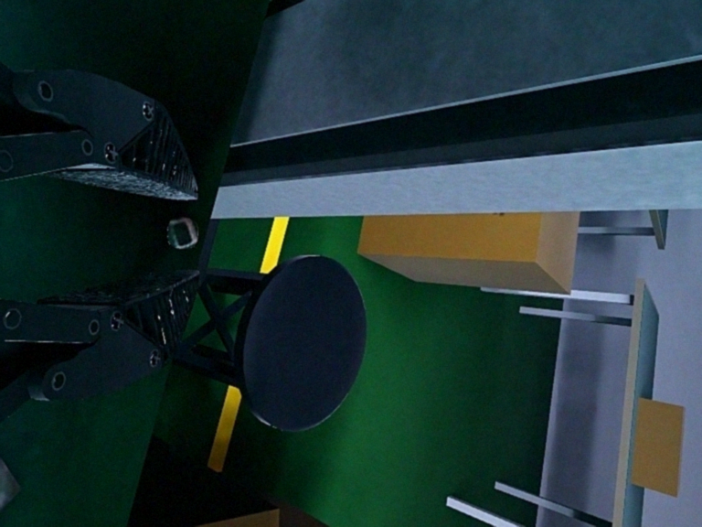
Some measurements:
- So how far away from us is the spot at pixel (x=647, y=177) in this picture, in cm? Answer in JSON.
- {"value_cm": 19.1}
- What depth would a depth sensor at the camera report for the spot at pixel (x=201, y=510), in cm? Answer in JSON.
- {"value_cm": 46.4}
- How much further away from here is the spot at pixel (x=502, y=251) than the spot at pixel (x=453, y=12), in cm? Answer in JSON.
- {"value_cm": 103.5}
